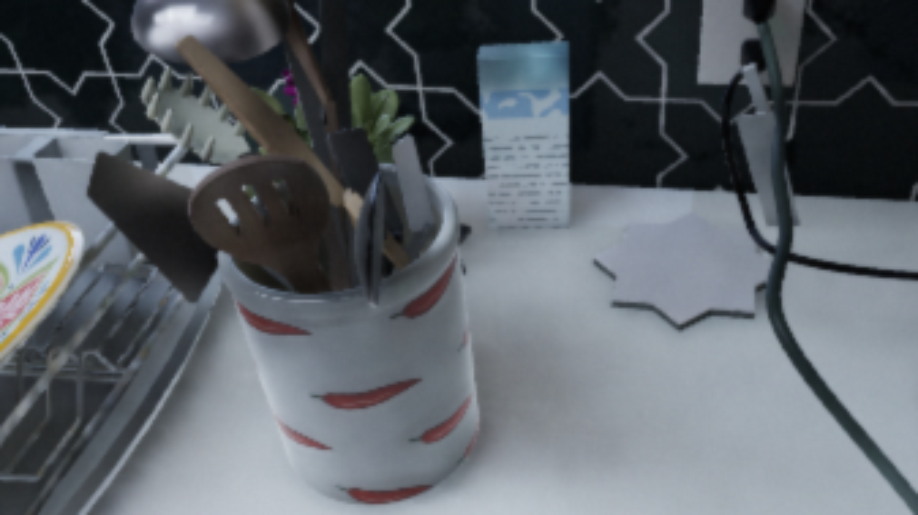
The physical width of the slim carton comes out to 7 centimeters.
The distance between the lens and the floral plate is 63 centimeters.
